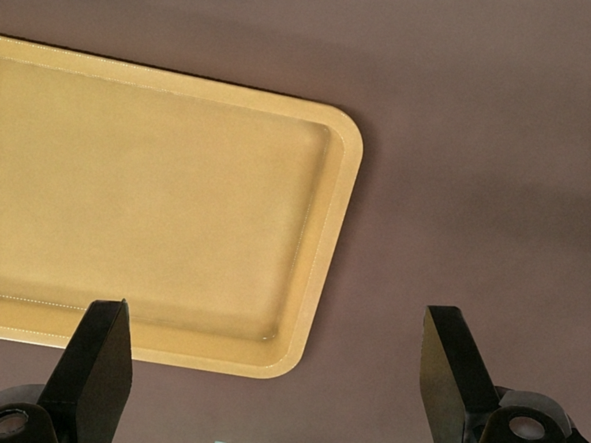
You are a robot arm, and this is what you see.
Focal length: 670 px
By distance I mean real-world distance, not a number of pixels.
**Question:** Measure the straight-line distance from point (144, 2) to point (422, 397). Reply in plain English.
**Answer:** Measured point to point, point (144, 2) and point (422, 397) are 15.7 in apart.

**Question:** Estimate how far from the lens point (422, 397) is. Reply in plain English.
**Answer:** The depth of point (422, 397) is 5.8 in.

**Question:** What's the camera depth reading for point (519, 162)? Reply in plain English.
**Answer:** Seen from the camera, point (519, 162) lies at a depth of 21.2 in.

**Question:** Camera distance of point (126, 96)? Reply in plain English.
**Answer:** From the lens, point (126, 96) is about 19.7 in away.

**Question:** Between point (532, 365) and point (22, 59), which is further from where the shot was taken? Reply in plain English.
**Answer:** Given point (22, 59) and point (532, 365), the farther one from the lens is point (532, 365).

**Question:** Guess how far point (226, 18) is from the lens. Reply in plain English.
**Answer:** From the lens, point (226, 18) is about 18.8 in away.

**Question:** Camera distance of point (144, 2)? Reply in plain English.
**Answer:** The estimated depth of point (144, 2) from the camera is 18.5 in.

